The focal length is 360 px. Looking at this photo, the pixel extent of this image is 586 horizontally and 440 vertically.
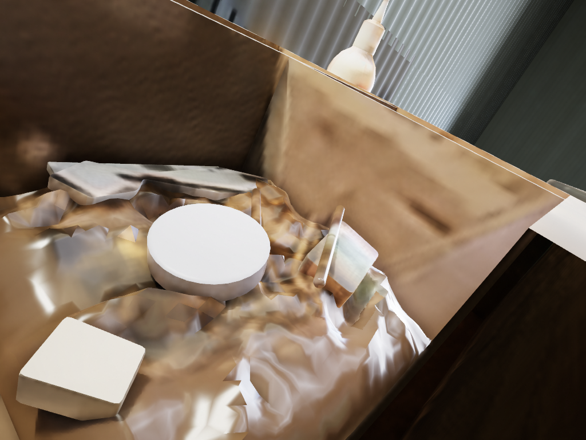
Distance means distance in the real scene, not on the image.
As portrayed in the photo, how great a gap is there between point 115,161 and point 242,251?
5.5cm

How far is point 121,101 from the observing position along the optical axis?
10.0 centimetres

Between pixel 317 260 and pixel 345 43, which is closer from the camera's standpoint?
pixel 317 260

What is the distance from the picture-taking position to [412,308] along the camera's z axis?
4.86 inches

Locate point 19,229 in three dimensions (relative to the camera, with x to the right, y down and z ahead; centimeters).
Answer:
(-5.8, 0.2, 7.6)

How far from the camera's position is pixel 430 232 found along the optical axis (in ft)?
0.38

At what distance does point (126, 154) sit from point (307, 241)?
0.06 m

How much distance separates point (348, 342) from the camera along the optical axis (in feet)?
0.29

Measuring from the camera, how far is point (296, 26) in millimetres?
1398

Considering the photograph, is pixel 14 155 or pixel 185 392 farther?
pixel 14 155

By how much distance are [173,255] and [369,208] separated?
71 mm

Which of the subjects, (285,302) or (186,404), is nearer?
(186,404)

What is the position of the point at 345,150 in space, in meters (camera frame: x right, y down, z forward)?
(0.019, -0.024, 0.127)

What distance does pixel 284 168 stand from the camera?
5.53 inches

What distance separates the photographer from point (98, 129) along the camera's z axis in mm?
101

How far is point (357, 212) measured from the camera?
12.8 cm

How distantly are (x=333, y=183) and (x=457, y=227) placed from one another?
1.73 inches
